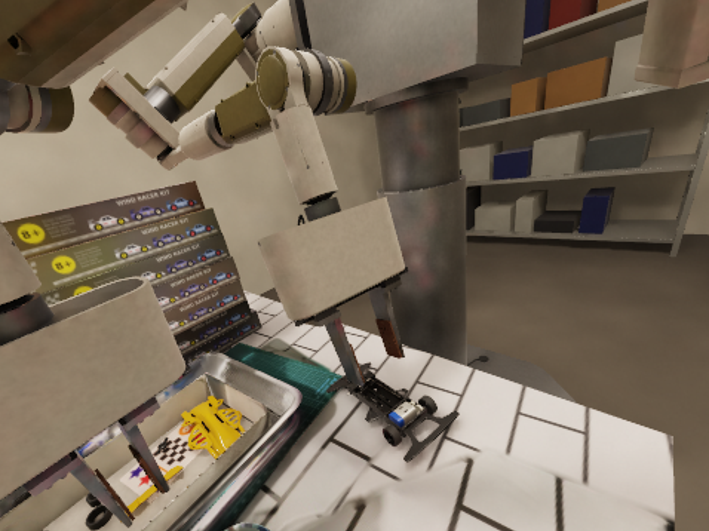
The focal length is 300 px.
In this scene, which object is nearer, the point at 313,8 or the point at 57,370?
the point at 57,370

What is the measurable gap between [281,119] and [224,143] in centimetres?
19.2

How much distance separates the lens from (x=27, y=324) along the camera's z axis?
6.21 inches

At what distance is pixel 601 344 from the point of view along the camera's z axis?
57.35 inches

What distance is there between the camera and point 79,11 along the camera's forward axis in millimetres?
123

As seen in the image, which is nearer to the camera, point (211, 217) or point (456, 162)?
point (211, 217)

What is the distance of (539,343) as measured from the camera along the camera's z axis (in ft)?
5.005

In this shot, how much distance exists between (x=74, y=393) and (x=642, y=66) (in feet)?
1.149

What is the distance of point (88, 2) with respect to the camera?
4.78 inches

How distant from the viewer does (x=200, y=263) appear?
0.457m

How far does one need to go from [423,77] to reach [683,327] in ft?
6.048

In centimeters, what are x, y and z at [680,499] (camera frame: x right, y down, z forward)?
(88.4, 65.0, 83.8)

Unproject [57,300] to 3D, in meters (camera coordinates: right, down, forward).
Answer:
(-0.356, 0.044, 0.331)

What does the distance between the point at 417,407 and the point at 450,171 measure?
37.7cm

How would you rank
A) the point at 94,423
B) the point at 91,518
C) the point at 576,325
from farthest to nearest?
the point at 576,325 > the point at 91,518 > the point at 94,423

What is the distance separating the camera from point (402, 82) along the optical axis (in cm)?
46.3

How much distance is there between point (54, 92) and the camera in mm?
187

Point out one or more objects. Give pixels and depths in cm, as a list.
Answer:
- dark car kit box (165, 241): 41.5 cm
- yellow body shell (226, 430): 32.9 cm
- black chassis (402, 410): 32.0 cm
